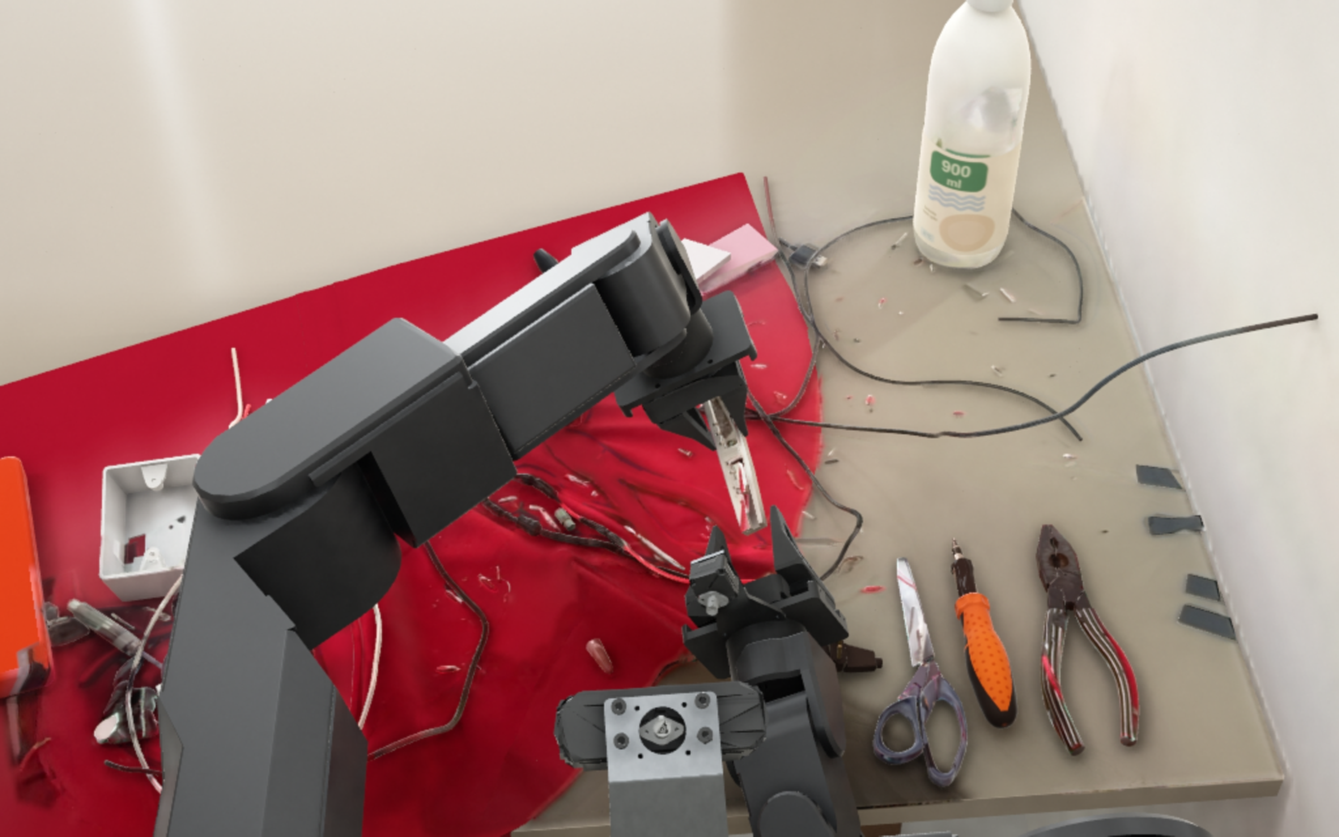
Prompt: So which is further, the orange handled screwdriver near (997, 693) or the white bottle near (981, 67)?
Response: Farther: the white bottle

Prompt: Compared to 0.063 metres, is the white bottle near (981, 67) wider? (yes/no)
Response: Yes

